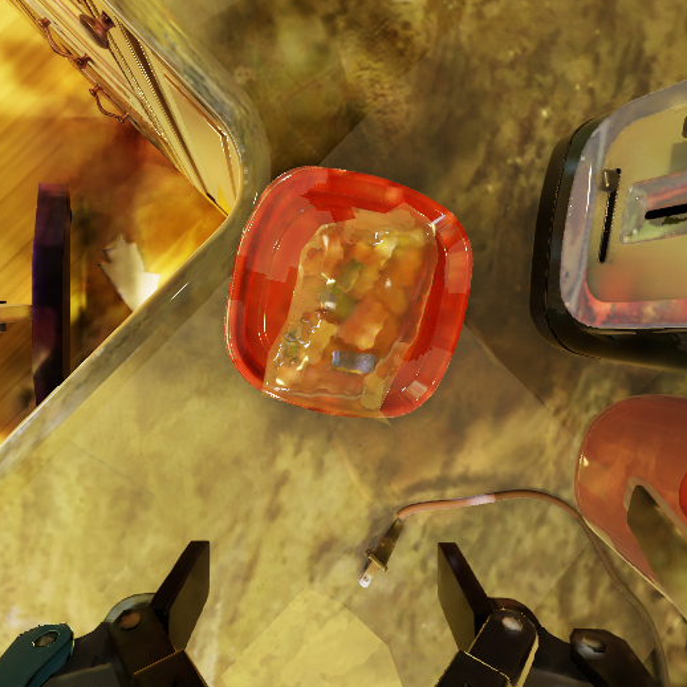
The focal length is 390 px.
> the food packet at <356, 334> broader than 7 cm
yes
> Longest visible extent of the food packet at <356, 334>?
It's about 13.0 cm long.
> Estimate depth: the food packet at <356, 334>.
Looks like 23.3 cm.
